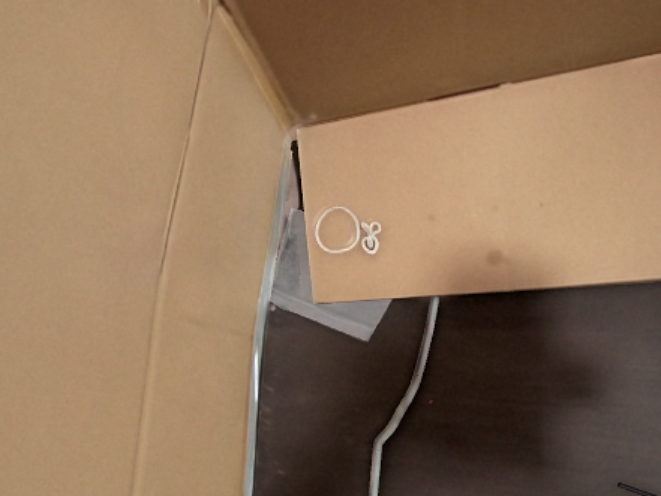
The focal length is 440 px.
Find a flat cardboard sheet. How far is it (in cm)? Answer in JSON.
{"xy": [529, 192], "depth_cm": 38.0}
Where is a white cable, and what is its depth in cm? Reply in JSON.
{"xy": [375, 454], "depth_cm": 38.1}
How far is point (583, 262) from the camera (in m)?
0.36
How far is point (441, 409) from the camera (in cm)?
38.2
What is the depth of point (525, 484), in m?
0.35
